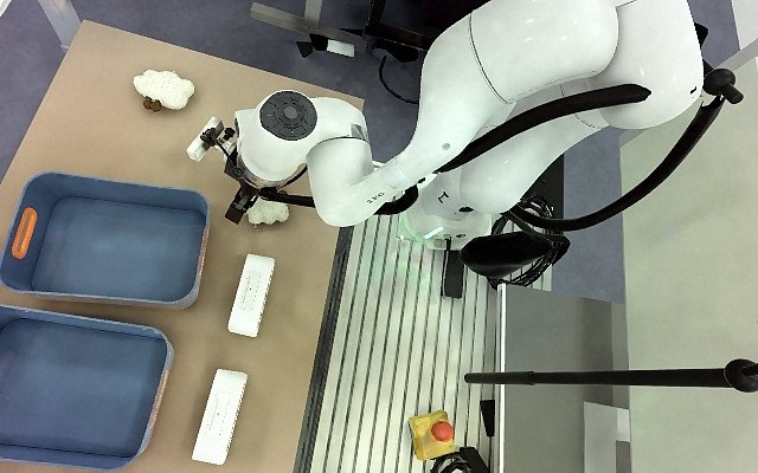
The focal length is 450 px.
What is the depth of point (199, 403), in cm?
76.1
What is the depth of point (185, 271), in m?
0.811
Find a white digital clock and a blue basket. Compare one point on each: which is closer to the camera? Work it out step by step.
White digital clock: at (219, 432), depth ≈ 69.3 cm
Blue basket: at (81, 233), depth ≈ 78.8 cm
Depths: 69.3 < 78.8
Closer: white digital clock
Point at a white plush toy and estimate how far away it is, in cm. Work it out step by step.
Position in the image: (174, 92)
Edge pixels: (163, 70), (163, 106)
Apparent span = 106 - 70 = 36 px
Physical span ≈ 7.2 cm
Distance from the camera = focal length × physical span / apparent span = 450 × 7.2 / 36 = 90.0 cm
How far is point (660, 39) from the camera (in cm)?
44.3
